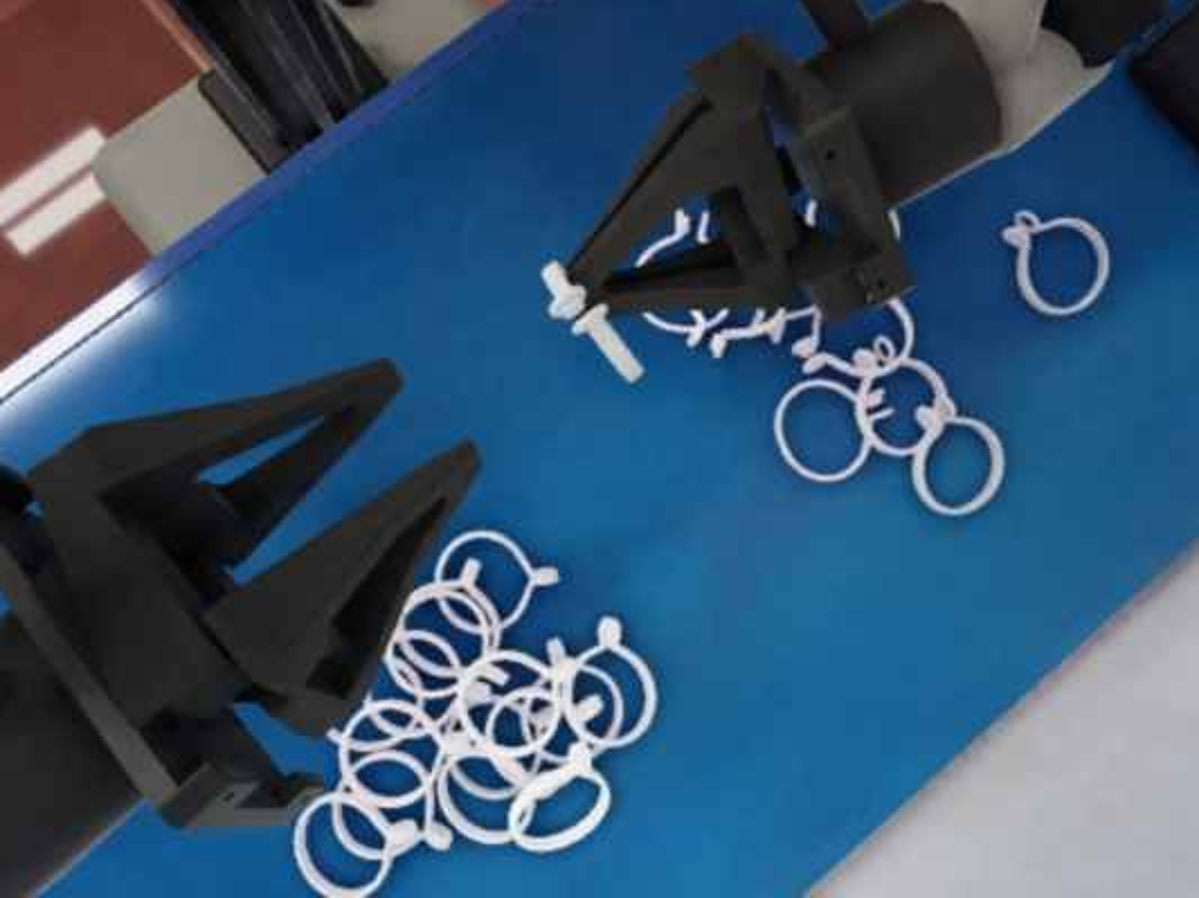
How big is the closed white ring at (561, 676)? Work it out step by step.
Real span ≈ 4.4 cm
Edges: (461, 678), (559, 716)
Span in pixels = √((559 - 461)² + (716 - 678)²) = 105 px
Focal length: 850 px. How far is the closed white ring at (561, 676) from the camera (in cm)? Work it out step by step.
Depth = focal length × real span / span in pixels = 850 × 4.4 / 105 = 35.6 cm
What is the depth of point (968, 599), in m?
0.399
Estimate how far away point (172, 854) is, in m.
0.364
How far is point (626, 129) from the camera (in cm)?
40.0
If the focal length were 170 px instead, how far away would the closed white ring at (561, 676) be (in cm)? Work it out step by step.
Depth = focal length × real span / span in pixels = 170 × 4.4 / 105 = 7.1 cm
